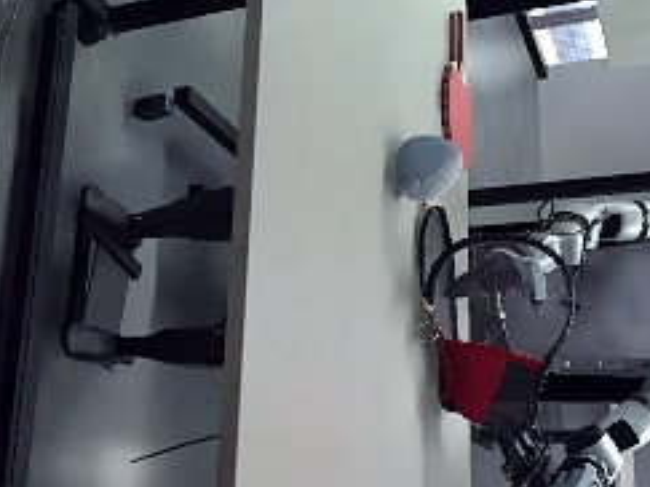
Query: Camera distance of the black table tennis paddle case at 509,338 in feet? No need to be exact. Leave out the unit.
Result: 4
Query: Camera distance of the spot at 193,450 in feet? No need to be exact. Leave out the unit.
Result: 7
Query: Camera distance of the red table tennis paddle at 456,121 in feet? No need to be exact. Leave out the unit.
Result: 5
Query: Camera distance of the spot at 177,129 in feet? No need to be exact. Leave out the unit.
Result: 8
